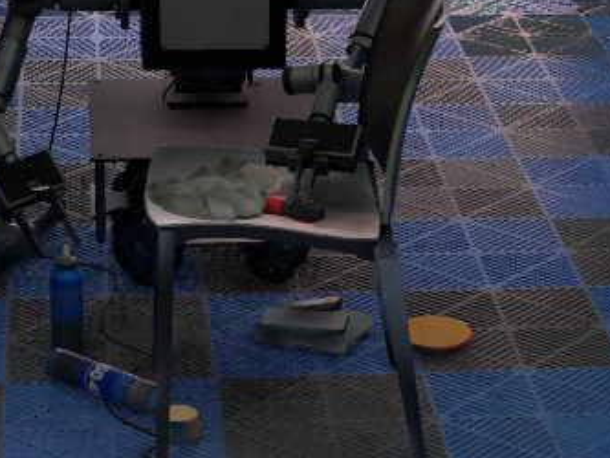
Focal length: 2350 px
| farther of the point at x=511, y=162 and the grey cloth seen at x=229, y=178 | the point at x=511, y=162 |
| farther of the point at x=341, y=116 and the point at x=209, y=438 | the point at x=341, y=116 |
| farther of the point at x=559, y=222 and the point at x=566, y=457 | the point at x=559, y=222 |
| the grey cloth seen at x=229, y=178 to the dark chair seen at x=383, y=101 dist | 0.33 m |
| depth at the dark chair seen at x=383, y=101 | 4.23 m |
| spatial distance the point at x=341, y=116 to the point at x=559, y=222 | 0.85 m |
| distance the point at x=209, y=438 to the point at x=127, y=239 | 0.74 m |
